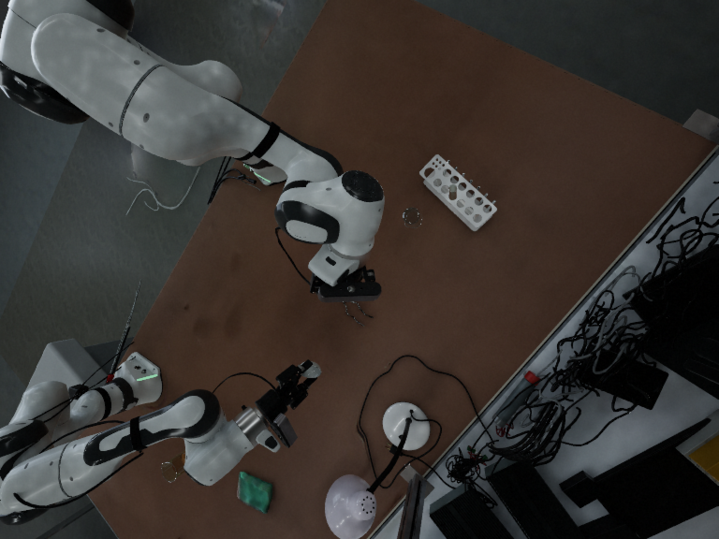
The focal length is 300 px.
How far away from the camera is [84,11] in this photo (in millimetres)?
382

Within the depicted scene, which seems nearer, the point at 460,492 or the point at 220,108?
the point at 220,108

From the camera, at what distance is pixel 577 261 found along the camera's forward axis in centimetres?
80.2

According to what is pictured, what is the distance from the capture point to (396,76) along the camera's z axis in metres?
0.944

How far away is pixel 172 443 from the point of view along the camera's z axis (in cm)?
122.8

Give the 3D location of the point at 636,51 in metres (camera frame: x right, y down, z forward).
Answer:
(1.268, -0.998, 1.387)

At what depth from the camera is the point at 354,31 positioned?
985mm

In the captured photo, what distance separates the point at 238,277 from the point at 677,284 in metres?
1.279

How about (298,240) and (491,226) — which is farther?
(491,226)

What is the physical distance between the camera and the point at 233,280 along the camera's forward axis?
1.133 metres

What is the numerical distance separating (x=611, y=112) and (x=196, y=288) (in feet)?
4.709

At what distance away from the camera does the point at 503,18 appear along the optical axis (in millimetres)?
1552

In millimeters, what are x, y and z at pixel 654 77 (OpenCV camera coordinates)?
(1335, -869, 1366)

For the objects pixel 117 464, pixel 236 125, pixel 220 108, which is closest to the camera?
pixel 220 108

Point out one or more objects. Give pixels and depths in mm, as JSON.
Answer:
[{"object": "white desk lamp", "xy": [350, 508], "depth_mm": 641}, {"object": "grey cylinder", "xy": [524, 384], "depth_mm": 812}, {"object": "small black block", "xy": [585, 487], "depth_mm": 773}, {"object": "computer", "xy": [469, 526], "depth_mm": 846}, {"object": "green folded cloth", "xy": [255, 495], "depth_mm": 1086}, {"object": "white test tube rack", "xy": [474, 213], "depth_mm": 784}]

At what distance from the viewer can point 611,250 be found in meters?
0.779

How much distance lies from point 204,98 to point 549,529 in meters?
1.208

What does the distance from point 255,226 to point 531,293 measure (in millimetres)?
923
